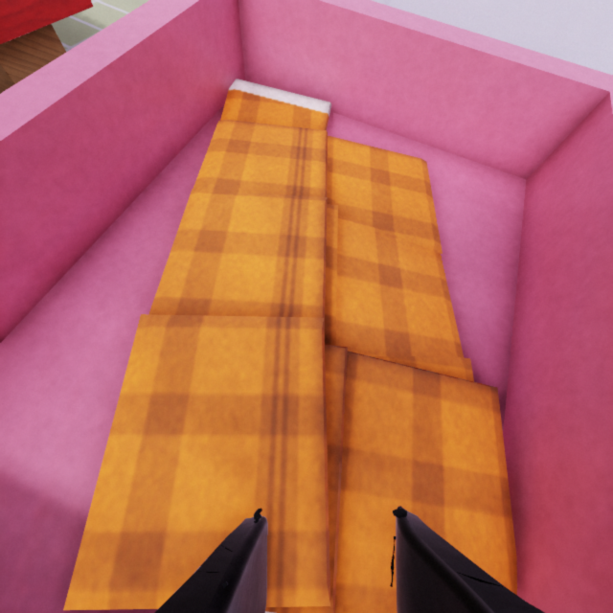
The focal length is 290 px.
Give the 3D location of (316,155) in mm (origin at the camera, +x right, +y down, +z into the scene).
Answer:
(6, -97, 186)

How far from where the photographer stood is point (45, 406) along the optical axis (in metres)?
0.130

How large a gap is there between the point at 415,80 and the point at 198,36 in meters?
0.144

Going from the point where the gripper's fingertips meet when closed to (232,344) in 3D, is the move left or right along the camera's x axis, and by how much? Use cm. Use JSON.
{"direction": "left", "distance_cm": 3.6}

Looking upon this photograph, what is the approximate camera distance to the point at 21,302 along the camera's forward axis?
0.142 metres

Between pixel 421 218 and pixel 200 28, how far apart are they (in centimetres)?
18.1

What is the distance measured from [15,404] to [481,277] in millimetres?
253

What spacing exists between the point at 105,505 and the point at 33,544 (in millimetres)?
53

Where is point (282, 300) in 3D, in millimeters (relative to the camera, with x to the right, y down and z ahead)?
(-11, -3, 129)

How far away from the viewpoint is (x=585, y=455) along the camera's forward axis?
10.2 cm

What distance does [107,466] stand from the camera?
0.316 feet

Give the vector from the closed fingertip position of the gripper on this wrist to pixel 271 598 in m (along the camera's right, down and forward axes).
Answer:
(-0.017, 0.026, 0.015)

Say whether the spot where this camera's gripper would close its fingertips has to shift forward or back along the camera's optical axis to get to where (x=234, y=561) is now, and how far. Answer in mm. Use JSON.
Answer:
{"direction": "back", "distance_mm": 19}

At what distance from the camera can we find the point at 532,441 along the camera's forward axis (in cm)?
12.5

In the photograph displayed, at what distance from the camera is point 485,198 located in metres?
0.213

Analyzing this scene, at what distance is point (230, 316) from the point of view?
12.1 centimetres

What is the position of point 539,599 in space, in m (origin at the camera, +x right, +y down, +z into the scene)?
(0.078, 0.098, 0.097)

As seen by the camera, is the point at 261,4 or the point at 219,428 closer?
the point at 219,428

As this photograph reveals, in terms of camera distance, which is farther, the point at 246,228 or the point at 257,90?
the point at 257,90

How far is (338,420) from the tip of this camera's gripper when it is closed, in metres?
0.042

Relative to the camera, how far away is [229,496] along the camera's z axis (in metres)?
0.093

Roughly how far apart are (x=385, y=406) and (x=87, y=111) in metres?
0.190

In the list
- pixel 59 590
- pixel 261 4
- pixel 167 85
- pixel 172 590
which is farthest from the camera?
pixel 261 4

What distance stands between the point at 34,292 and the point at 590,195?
0.946 feet

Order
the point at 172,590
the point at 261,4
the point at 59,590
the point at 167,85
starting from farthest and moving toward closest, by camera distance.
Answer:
1. the point at 261,4
2. the point at 167,85
3. the point at 59,590
4. the point at 172,590

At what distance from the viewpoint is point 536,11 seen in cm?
24.6

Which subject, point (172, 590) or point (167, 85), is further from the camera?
point (167, 85)
